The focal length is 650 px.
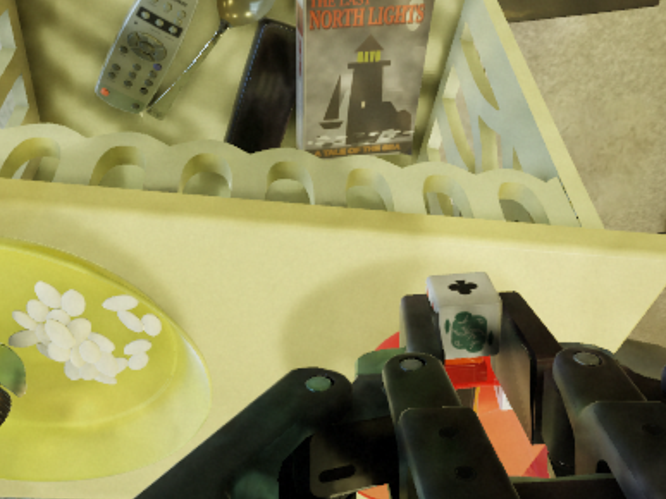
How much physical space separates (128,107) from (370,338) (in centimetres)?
38.8

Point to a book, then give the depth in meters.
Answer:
[363, 33], 0.520 meters

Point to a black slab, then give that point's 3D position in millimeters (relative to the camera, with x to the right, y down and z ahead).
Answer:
[260, 133], at (-68, -110, 612)

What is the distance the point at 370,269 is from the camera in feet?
0.909

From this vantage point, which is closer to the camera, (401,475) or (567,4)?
(401,475)

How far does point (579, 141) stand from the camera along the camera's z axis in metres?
1.635

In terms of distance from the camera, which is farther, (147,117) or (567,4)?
(567,4)

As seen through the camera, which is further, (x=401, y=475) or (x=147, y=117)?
(x=147, y=117)

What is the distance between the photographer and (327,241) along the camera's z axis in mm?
264

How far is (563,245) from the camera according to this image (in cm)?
27.3

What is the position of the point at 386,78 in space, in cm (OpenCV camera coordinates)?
(4.6, -14.7, 55.6)

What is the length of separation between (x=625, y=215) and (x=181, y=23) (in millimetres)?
1615

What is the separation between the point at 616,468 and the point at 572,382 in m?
0.025

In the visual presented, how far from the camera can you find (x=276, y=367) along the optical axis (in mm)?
326

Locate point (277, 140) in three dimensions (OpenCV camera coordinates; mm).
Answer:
(-52, -104, 618)

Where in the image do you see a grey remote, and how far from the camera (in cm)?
(135, 64), 55.4 cm

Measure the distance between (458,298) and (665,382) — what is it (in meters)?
0.050

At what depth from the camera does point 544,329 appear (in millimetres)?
143

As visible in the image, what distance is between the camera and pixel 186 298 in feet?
0.942

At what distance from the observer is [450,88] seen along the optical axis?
58.4 cm
